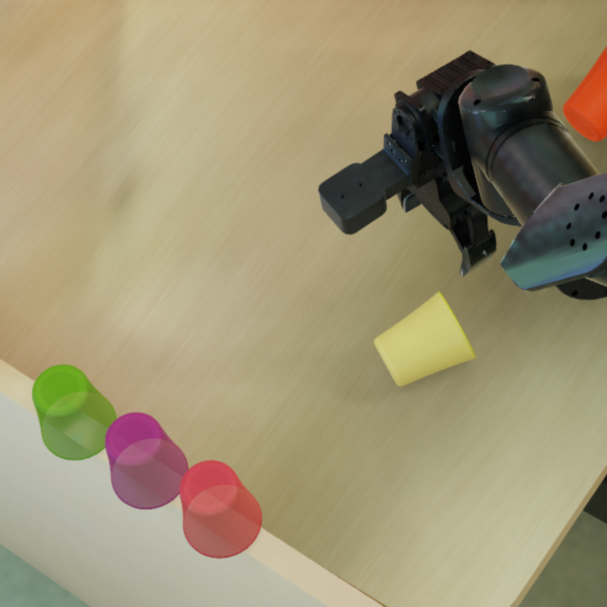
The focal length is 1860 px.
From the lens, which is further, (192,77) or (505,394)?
(192,77)

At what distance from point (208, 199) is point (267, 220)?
0.242ft

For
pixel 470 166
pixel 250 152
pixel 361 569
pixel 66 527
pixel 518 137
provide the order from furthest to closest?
pixel 66 527
pixel 250 152
pixel 361 569
pixel 470 166
pixel 518 137

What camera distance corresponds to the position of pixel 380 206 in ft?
5.460

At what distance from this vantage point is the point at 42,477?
82.90 inches

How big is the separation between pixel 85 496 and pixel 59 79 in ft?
1.590

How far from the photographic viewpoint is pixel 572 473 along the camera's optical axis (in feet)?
6.003

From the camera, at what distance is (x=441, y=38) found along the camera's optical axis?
210.7cm

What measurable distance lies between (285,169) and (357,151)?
0.082 meters

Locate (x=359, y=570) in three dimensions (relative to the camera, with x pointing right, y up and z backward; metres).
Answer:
(0.055, -0.259, -1.809)

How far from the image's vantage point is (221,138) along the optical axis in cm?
207.9

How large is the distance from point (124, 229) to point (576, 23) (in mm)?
556

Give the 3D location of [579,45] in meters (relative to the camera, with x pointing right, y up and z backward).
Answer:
(0.308, 0.287, -2.078)

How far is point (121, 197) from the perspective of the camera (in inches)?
80.99

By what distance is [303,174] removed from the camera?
2041 mm

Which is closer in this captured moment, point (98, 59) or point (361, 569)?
point (361, 569)

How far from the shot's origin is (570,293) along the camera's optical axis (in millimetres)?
1442
